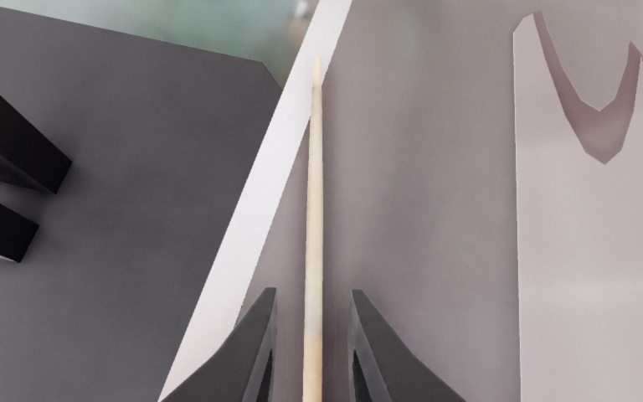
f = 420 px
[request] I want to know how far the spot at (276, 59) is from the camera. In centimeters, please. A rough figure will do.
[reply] 96 cm
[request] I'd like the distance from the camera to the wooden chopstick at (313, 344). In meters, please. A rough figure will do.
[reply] 0.12 m
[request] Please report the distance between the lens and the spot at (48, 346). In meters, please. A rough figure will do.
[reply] 0.48 m
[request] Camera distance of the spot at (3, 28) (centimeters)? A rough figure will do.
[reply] 65 cm
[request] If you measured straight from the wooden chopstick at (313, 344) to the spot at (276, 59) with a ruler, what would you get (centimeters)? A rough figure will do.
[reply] 93 cm
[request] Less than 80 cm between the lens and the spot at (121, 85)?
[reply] Yes
